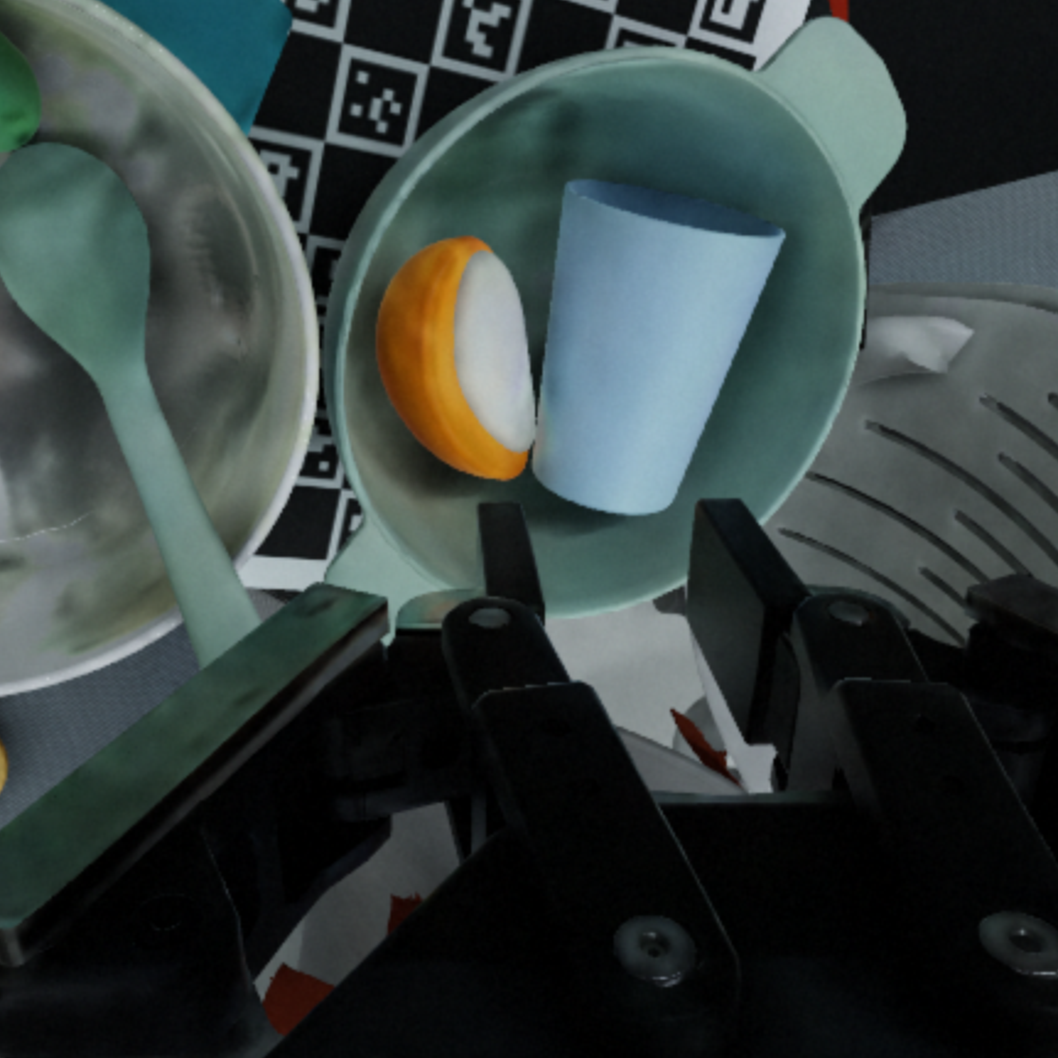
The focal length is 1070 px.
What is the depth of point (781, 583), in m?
0.141
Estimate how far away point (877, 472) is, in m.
0.527
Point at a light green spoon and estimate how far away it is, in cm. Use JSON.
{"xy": [67, 200], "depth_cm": 21.7}
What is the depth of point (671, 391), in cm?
23.0
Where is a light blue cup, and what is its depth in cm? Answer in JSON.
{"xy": [619, 254], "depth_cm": 21.8}
